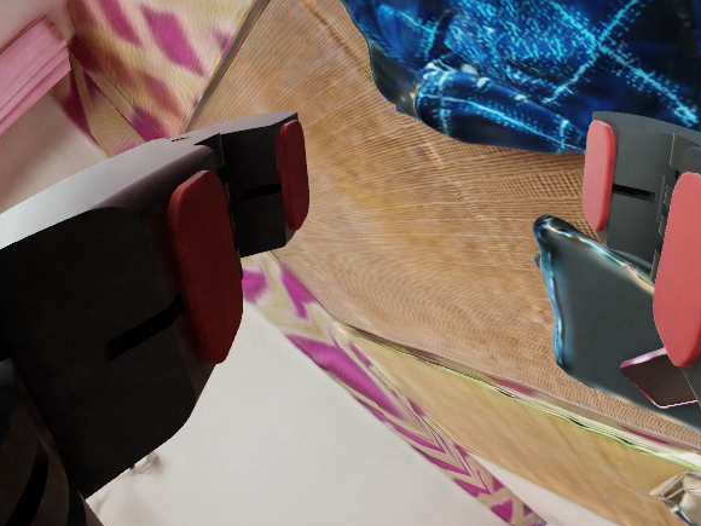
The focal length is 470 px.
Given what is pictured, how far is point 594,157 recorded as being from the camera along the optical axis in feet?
0.44

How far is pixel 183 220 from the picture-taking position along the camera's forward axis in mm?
73

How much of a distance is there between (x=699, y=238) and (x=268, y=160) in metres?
0.11

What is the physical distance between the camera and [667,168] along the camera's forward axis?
105mm

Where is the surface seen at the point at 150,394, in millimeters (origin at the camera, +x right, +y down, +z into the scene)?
(-33, 20, 70)

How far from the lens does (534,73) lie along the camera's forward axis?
0.852 feet

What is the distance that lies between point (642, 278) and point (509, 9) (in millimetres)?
251

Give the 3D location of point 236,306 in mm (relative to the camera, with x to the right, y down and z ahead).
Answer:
(-25, 9, 98)

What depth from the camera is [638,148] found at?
0.359 ft

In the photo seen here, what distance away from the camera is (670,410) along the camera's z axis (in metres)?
0.44

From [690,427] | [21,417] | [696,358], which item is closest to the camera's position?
[21,417]

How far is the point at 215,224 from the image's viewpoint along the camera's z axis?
8.9 centimetres

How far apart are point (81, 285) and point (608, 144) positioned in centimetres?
13.1

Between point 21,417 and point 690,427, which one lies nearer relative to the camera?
point 21,417

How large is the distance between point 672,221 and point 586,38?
0.611 ft

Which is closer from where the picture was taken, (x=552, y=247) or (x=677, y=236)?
(x=677, y=236)

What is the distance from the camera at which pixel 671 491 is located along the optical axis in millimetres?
594
